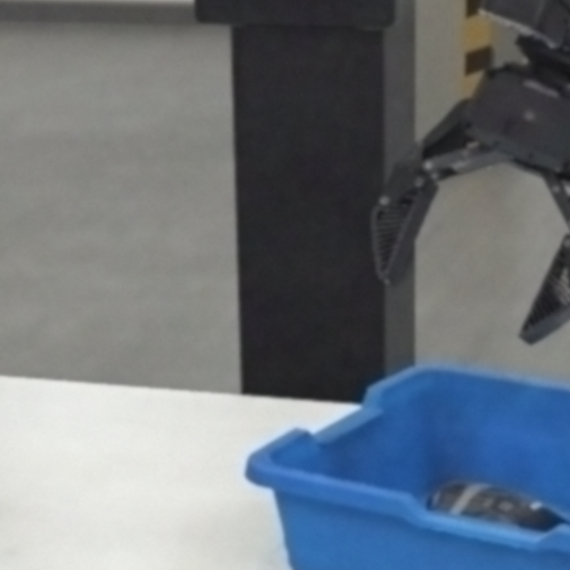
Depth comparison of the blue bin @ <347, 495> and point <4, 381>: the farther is point <4, 381>.
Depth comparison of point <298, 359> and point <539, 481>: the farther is point <298, 359>.
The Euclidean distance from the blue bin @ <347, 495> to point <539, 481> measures 0.2 m.
